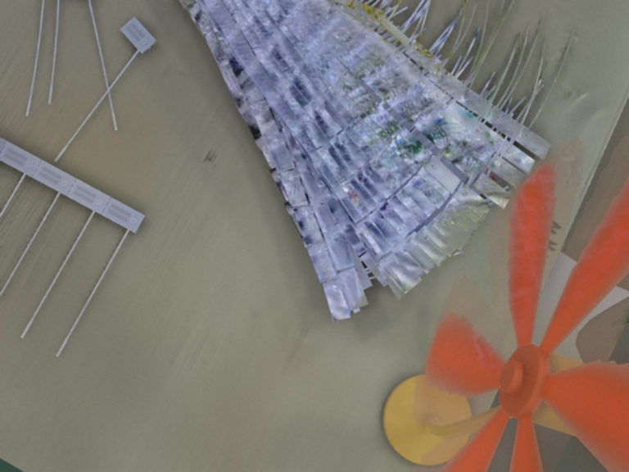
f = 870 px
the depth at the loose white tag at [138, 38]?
about 89.8 centimeters

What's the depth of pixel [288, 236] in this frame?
about 89.9 centimeters

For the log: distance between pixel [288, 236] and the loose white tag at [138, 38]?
about 25.6 centimeters

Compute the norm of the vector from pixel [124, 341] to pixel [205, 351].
about 8.0 centimeters

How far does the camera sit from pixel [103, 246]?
about 87.6 centimeters

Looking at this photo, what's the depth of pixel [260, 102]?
about 88.0 centimeters

